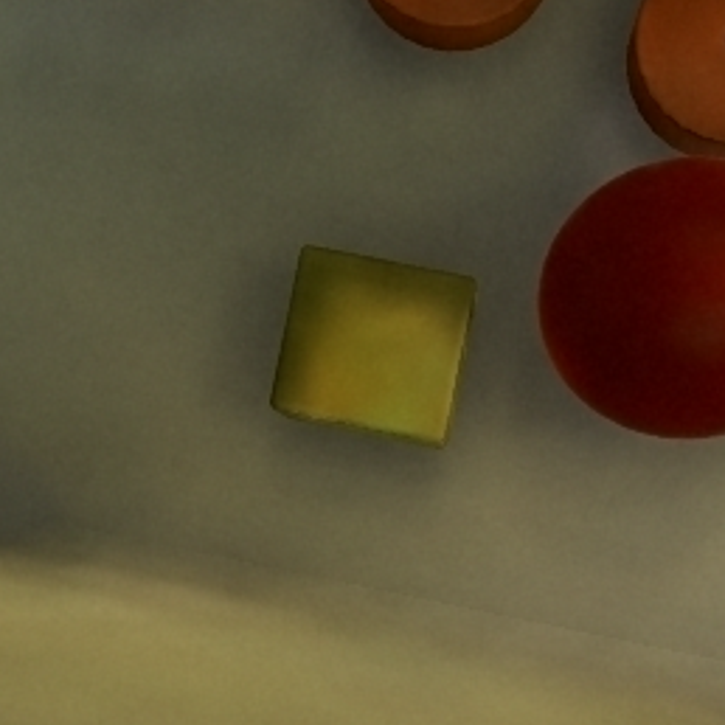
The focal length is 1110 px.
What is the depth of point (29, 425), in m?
0.203
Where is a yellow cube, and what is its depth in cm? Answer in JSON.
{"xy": [411, 327], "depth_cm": 18.4}
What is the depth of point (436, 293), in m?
0.184
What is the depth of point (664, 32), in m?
0.188
